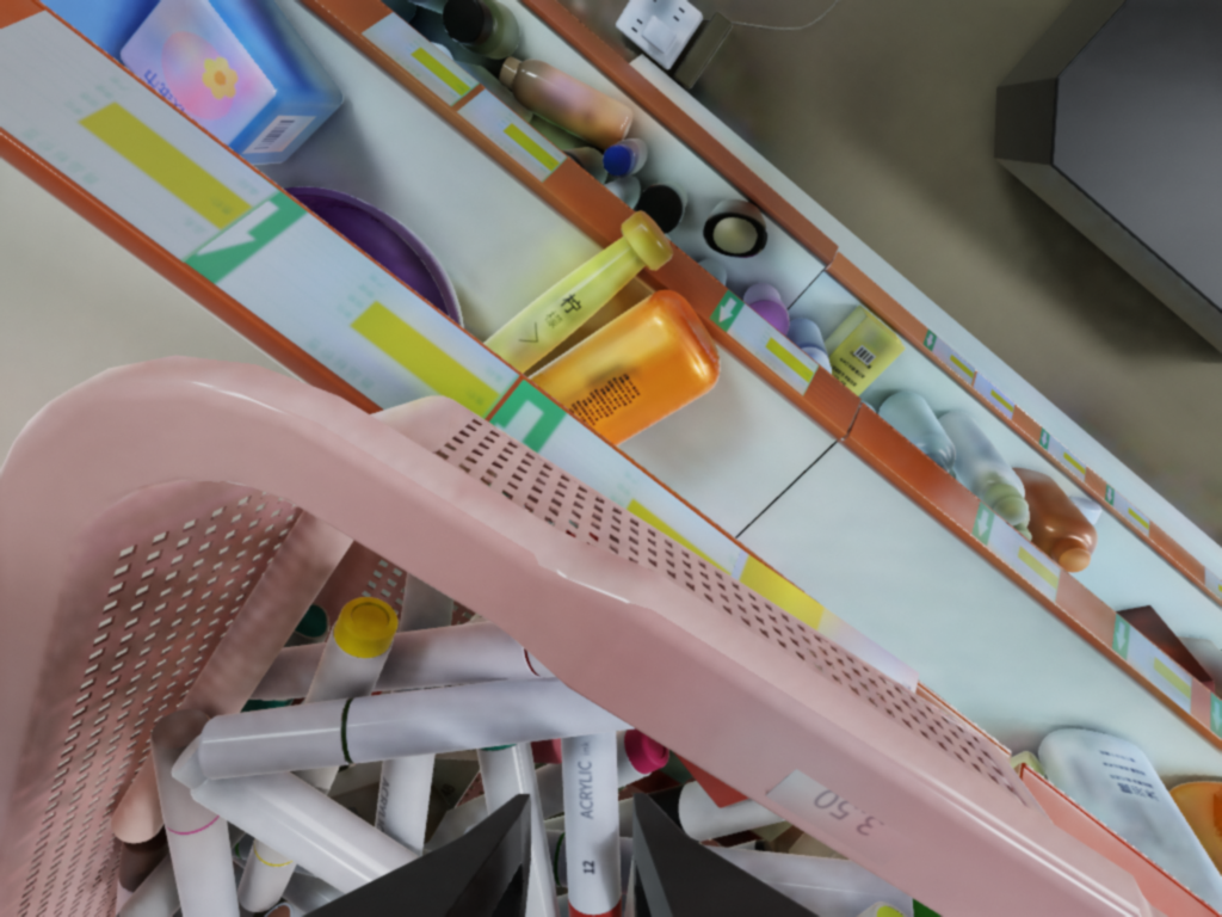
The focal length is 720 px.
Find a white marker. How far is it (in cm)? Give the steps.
Location: (368, 652)
Opposite edges: (325, 645), (383, 666)
Size in the image = √((383 - 325)² + (666 - 645)²) = 62 px
Physical size ≈ 1.3 cm
Depth = focal length × physical size / size in the image = 720 × 1.3 / 62 = 15.1 cm
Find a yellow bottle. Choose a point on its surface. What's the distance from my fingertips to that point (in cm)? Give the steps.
Where the fingertips would meet: pixel (582, 822), depth ≈ 15.5 cm
Yellow bottle: pixel (567, 306), depth ≈ 50.3 cm
Ahead = object depth - fingertip depth = 50.3 - 15.5 = 34.8 cm
Right of the fingertips ≈ -2.4 cm
Down from the fingertips ≈ -18.4 cm
Total distance = √(ahead² + right² + down²) = √(34.8² + (-2.4)² + (-18.4)²) = 39.4 cm
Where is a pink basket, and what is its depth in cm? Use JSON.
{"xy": [236, 437], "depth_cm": 9.7}
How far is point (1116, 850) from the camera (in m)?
0.252
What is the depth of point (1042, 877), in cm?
9.7
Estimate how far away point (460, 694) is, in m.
0.159
